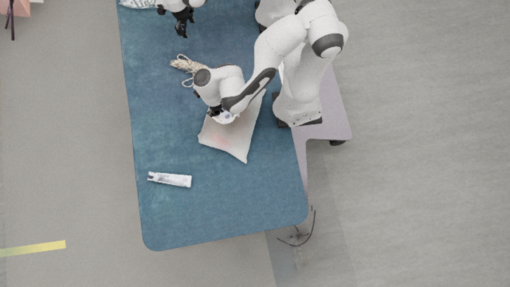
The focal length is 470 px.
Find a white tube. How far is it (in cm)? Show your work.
Location: (160, 178)
Endpoints: (153, 177), (191, 181)
Apparent size = sqrt((191 - 153)**2 + (181 - 177)**2) = 38 px
Real size ~ 15.8 cm
Distance = focal length * real size / apparent size = 470 * 15.8 / 38 = 195.4 cm
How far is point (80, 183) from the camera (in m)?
2.704
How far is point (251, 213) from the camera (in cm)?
197.6
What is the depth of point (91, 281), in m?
2.526
